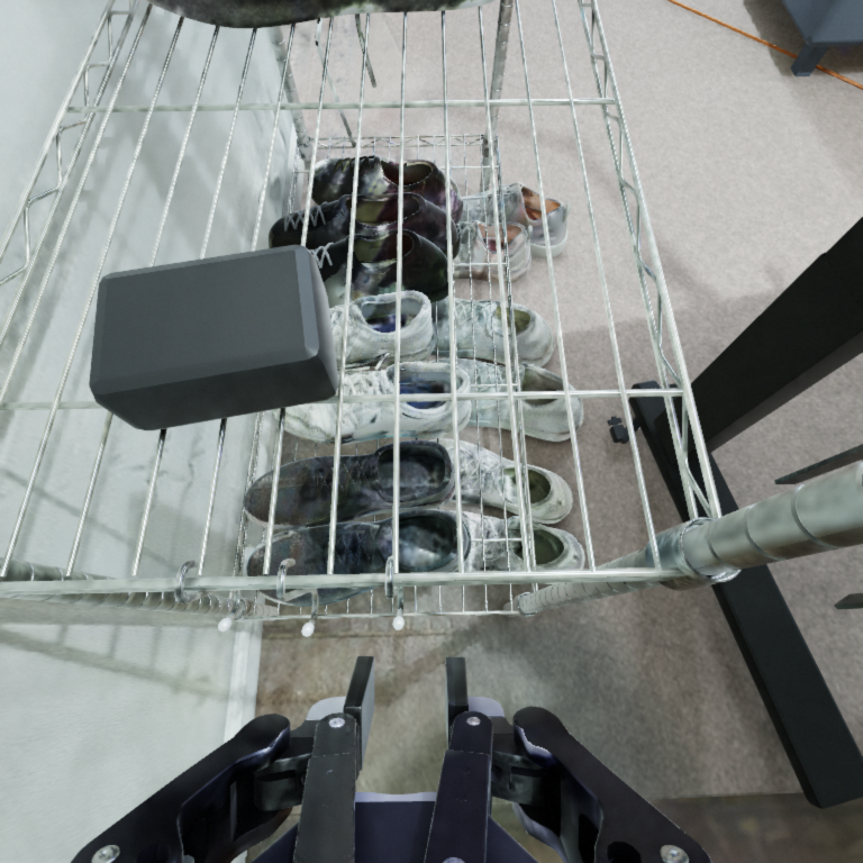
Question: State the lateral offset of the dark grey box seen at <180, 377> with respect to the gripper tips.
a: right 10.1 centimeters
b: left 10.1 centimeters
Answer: b

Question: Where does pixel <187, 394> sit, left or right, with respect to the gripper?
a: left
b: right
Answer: a

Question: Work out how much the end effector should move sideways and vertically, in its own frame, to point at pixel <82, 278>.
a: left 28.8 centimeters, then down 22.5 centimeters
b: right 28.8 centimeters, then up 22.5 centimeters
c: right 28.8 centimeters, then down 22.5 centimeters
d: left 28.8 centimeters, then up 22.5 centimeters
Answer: d

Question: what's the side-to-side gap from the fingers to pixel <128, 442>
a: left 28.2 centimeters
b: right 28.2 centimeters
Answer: a

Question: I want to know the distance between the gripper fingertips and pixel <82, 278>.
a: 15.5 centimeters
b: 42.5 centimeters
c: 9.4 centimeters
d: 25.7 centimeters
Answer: b

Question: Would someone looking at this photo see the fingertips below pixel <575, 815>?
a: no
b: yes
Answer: a

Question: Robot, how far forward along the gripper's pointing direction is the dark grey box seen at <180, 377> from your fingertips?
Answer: 1.6 centimeters.

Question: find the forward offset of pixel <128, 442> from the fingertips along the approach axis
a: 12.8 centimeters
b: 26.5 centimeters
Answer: b

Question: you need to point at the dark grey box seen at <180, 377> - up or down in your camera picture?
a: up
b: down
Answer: a

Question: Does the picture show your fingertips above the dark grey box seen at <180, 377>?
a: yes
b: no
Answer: b

